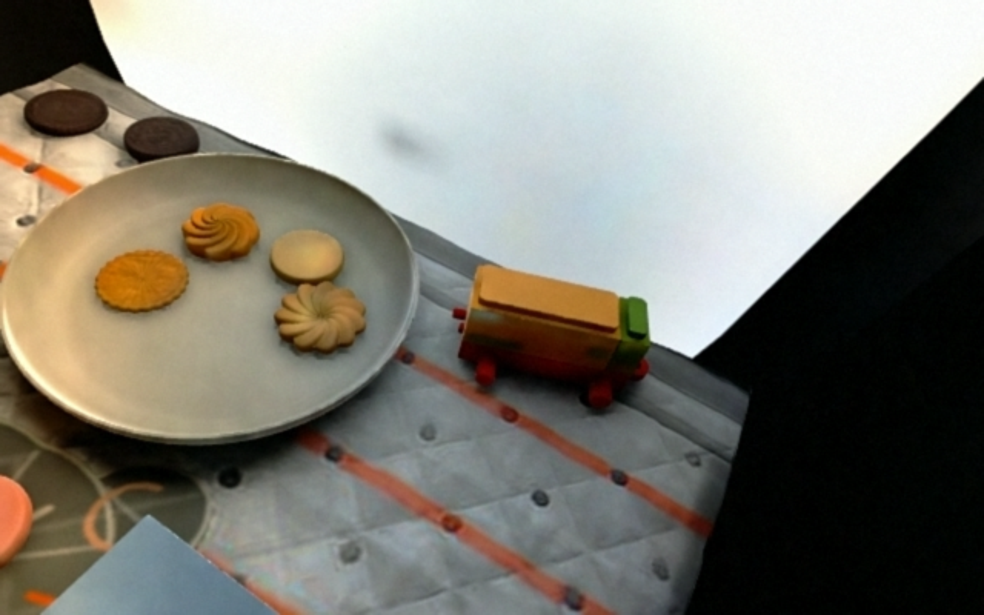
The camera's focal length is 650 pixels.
0.06 m wide hole, the swirl cookie near (236, 236) pass or not
yes
How far away from the viewer does the plate near (197, 345) sit?
about 0.322 m
Estimate the distance that separates the plate near (197, 345) and the swirl cookie near (236, 236).
about 0.069 m
How distant is the dark cookie near (77, 105) from the round cookie near (146, 288)?
about 0.171 m
